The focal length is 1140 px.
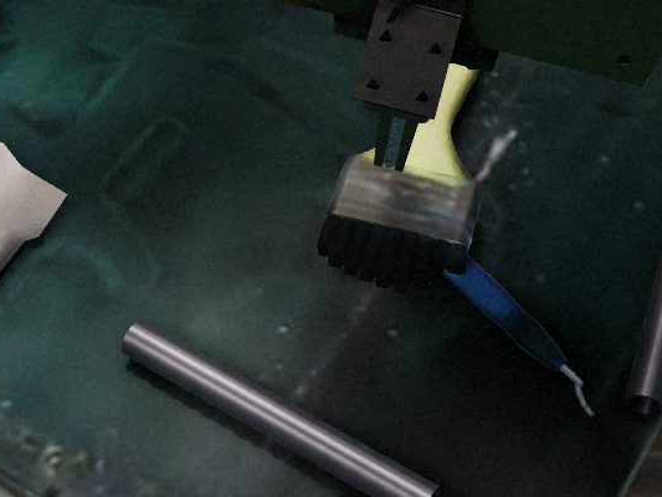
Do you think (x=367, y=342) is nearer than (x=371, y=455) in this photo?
No

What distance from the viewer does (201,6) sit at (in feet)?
1.936

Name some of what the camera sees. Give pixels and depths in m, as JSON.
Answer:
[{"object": "grey cylinder", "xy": [400, 483], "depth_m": 0.419}]

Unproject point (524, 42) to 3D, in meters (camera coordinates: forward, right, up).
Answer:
(0.367, 0.062, 0.066)

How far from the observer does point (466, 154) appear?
1.724 ft

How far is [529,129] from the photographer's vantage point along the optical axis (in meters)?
0.532

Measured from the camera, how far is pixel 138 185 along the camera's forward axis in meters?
0.525

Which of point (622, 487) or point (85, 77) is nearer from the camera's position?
point (622, 487)

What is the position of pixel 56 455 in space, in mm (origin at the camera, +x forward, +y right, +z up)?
(450, -108, -81)

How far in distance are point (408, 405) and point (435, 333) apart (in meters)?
0.035

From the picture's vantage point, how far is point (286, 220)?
509 mm

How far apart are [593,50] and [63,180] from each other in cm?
26.7

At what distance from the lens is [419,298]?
482 mm

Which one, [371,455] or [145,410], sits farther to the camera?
[145,410]

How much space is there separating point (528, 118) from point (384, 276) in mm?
126

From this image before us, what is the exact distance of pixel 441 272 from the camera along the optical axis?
46.6cm

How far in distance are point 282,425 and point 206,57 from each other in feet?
0.704

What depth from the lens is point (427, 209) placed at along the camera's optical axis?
0.476 meters
